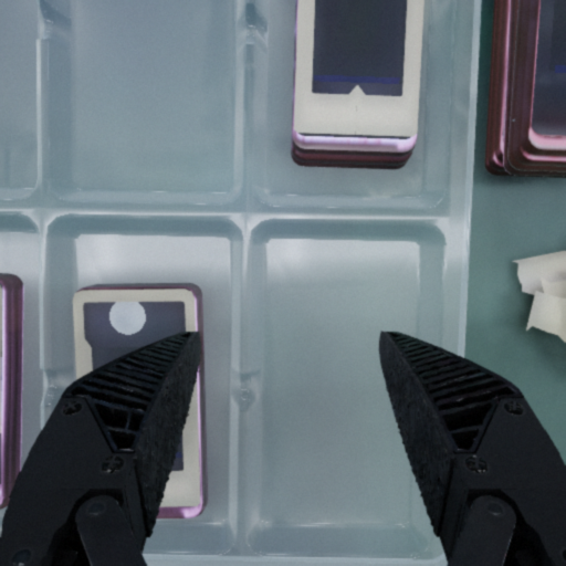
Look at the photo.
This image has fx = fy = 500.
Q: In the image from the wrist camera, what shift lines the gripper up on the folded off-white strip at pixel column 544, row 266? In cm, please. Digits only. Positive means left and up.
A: -11.6, 0.5
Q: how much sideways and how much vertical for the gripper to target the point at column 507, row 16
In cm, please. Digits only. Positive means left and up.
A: -8.9, 10.7
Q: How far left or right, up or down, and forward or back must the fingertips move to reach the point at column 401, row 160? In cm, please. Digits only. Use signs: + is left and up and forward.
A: -4.8, 5.1, 5.7
